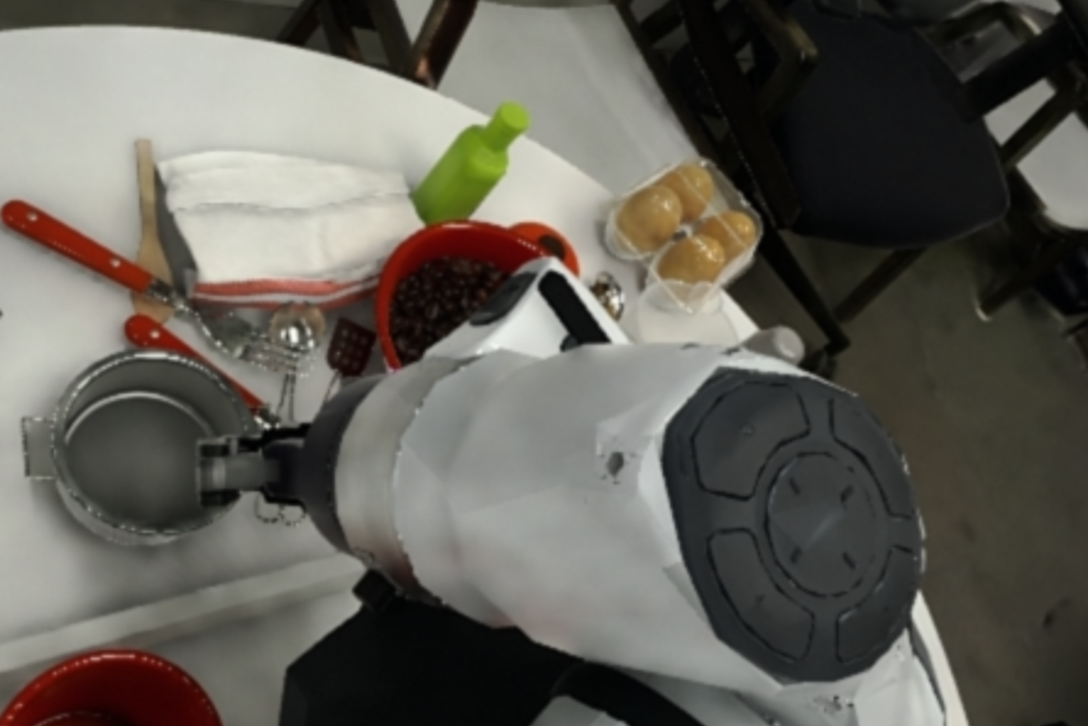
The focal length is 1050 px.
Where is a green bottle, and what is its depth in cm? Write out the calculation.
Pixel: (443, 196)
Edge pixels: (448, 146), (496, 184)
Size in the image = sqrt((496 - 448)^2 + (184 - 146)^2) = 61 px
Real size ≈ 4.1 cm
Distance from the camera = focal length * real size / size in the image = 1050 * 4.1 / 61 = 70.6 cm
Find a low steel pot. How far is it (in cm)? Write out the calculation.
Pixel: (118, 477)
Edge pixels: (85, 527), (197, 357)
Size in the image = sqrt((197 - 85)^2 + (527 - 357)^2) = 204 px
Real size ≈ 9.9 cm
Distance from the camera = focal length * real size / size in the image = 1050 * 9.9 / 204 = 51.0 cm
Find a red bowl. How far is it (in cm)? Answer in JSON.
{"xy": [416, 253], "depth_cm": 64.6}
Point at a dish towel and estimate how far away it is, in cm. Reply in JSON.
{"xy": [238, 250], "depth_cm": 60.3}
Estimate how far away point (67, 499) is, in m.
0.511
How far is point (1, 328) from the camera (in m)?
0.549
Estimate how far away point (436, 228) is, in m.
0.652
